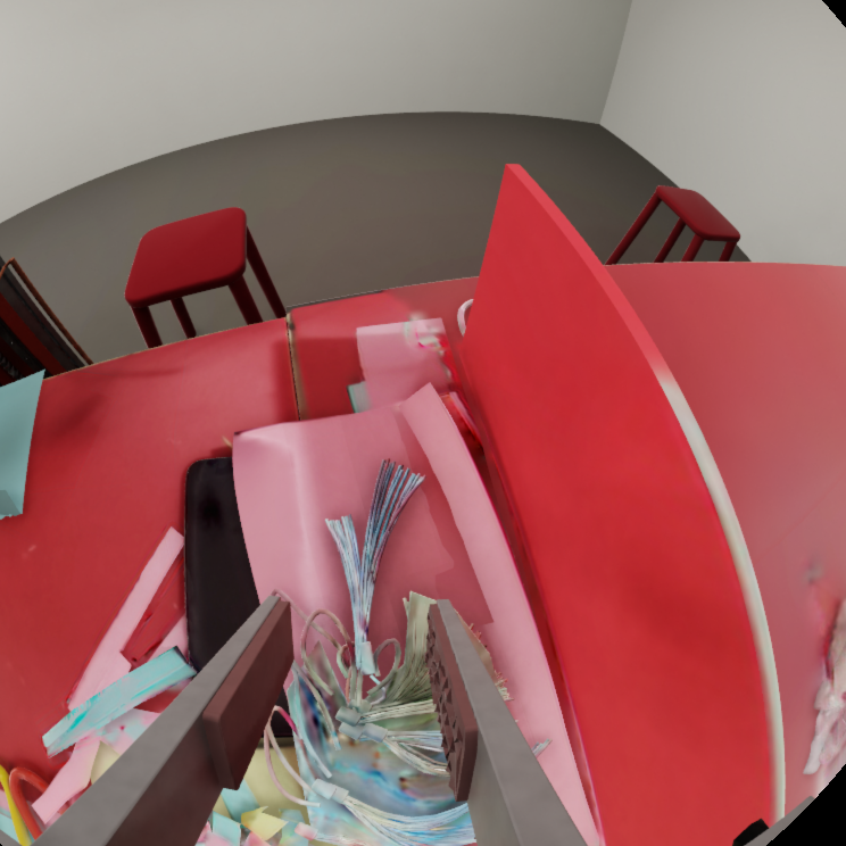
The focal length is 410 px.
Query: In the wrist camera image, what side-to-side and up-down translation aligns the tool tip with the blue paper strip near 160,665? In cm, please.
Result: 11.3 to the left, 7.3 down
Query: Relative to my fingertips, how far to the side is the pink paper strip near 175,545? In cm, please.
Result: 11.6 to the left
Query: How far forward must the end effector still travel before its fingertips come level with the pink paper strip near 175,545? In cm, please. Number only.
Result: 11.1
Query: Please estimate how far the blue paper strip near 160,665 lies ahead of the gripper tips along its pointing axis. In cm, please. Number only.
Result: 7.3
Query: How much should the hand move in the plane perpendicular to the gripper's axis to point right at the point at 317,334? In cm, please.
Result: 4.1 to the left, 12.9 up
Query: Would a 22cm advance of the TCP along its approach vector fall short of the blue tassel near 353,567?
Result: No
Query: For a straight-on approach to the point at 308,477, what lateral and vertical repositioning does the gripper need first? In cm, please.
Result: 3.5 to the left, 3.3 up
Query: Sideways distance, fingertips to the blue tassel near 353,567? In cm, please.
Result: 0.8 to the left
